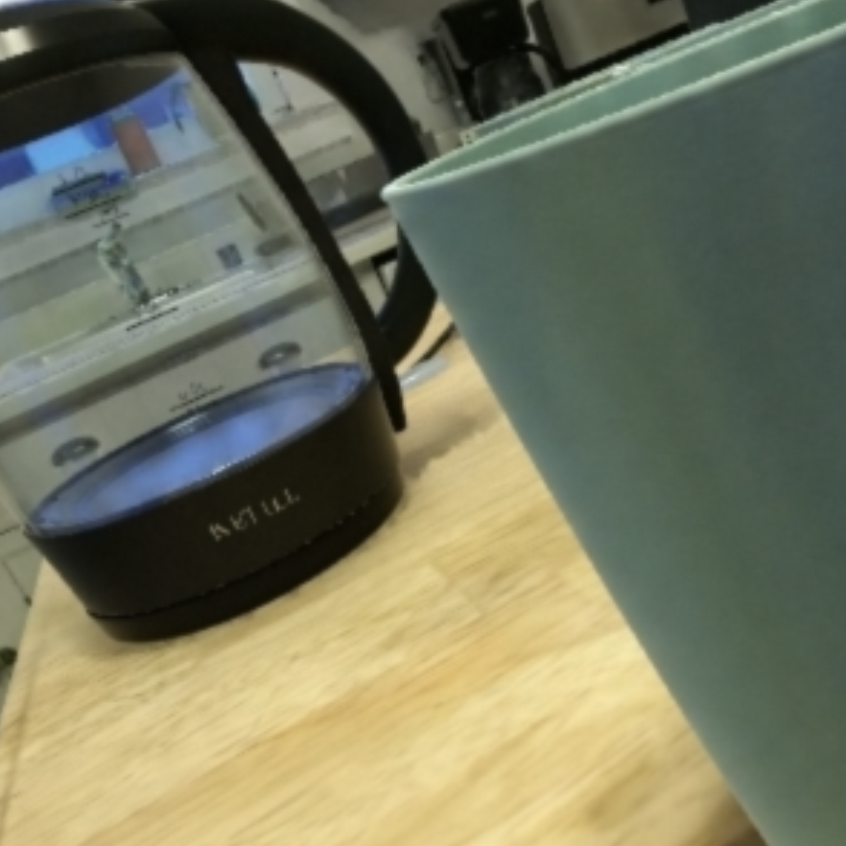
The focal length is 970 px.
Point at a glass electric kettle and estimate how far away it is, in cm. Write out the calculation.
Location: (133, 263)
Edges: (25, 3), (330, 528)
Size in pixels = √((330 - 25)² + (528 - 3)²) = 607 px
Physical size ≈ 20.1 cm
Depth = focal length · physical size / size in pixels = 970 · 20.1 / 607 = 32.1 cm
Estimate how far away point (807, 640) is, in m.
0.097
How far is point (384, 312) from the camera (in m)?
0.422
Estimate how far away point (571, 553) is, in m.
0.310
